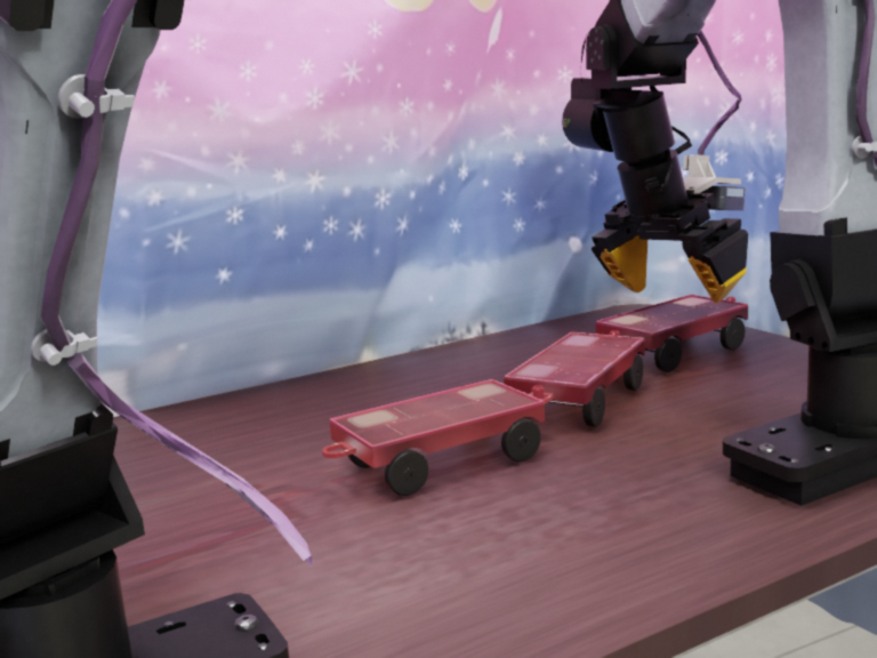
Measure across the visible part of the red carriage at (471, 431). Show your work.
Physical size ≈ 15.3 cm
Edge pixels: (351, 461), (544, 414)
Size in the image = √((544 − 351)² + (461 − 414)²) = 199 px
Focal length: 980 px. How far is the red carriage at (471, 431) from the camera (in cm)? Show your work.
Distance from the camera = focal length × physical size ÷ size in the image = 980 × 15.3 ÷ 199 = 75.3 cm
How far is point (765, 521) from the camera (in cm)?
63.1
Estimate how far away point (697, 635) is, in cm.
53.4
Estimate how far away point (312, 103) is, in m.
0.870
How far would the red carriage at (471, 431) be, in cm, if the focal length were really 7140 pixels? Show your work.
Distance from the camera = focal length × physical size ÷ size in the image = 7140 × 15.3 ÷ 199 = 549.0 cm
